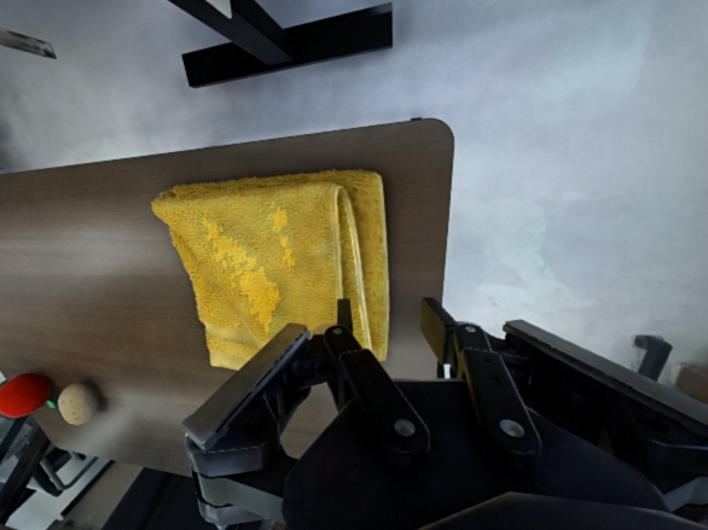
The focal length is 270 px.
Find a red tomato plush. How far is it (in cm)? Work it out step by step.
Position in the image: (11, 397)
Edge pixels: (16, 375), (27, 415)
Size in pixels = sqrt((27 - 16)**2 + (415 - 375)**2) = 41 px
Actual size ~ 5.5 cm
Distance = focal length * actual size / size in pixels = 270 * 5.5 / 41 = 36.2 cm
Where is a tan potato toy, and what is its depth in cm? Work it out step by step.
Position in the image: (73, 408)
Edge pixels: (70, 385), (88, 420)
Size in pixels = sqrt((88 - 70)**2 + (420 - 385)**2) = 39 px
Actual size ~ 5.5 cm
Distance = focal length * actual size / size in pixels = 270 * 5.5 / 39 = 38.1 cm
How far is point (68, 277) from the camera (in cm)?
29.9
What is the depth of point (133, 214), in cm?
24.6
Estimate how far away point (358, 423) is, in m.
0.075
